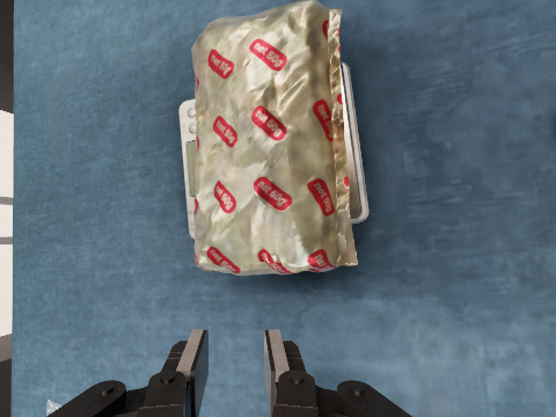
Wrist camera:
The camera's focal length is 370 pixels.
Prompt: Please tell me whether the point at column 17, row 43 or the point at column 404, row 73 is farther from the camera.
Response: The point at column 17, row 43 is further away.

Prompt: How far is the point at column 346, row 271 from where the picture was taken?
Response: Maybe 24 cm.

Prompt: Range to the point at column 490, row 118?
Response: Estimated at 23 cm.

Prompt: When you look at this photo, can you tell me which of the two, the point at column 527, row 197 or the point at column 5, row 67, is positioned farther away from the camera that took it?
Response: The point at column 5, row 67 is the farther one.

